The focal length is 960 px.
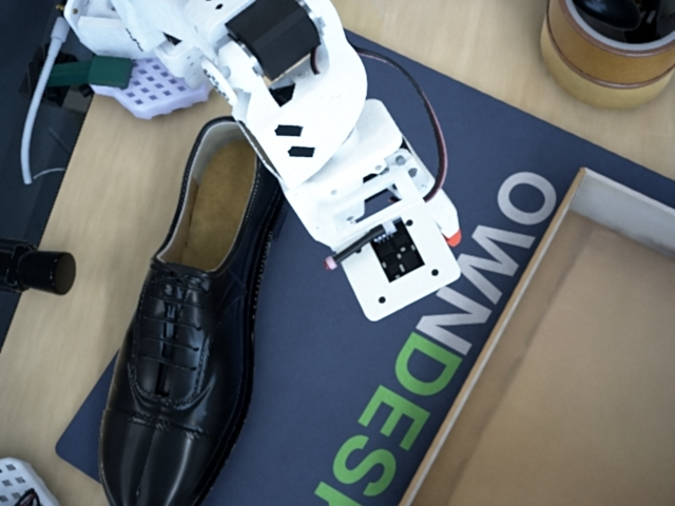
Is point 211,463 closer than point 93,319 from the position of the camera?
Yes

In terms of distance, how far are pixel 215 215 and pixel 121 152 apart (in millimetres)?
109

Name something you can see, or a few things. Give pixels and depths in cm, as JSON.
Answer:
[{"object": "black shoe", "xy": [186, 410], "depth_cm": 60.7}]

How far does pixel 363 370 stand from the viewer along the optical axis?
0.659 m

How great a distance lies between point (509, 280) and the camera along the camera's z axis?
66.9 centimetres

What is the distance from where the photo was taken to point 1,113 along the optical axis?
62.39 inches

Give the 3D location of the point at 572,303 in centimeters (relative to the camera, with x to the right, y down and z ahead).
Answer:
(16.0, 3.4, 65.7)

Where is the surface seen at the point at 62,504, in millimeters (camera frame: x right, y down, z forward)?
(-185, 170, 651)

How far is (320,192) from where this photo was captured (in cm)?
47.6

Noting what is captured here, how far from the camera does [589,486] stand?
2.036 ft

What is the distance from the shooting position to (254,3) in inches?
17.49

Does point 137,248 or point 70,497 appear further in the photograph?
point 137,248

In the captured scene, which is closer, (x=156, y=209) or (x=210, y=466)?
(x=210, y=466)

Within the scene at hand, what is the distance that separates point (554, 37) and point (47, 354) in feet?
1.384

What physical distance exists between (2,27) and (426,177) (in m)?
1.341

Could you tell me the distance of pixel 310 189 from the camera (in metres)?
0.477

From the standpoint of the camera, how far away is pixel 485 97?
712mm

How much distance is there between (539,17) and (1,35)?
116.7cm
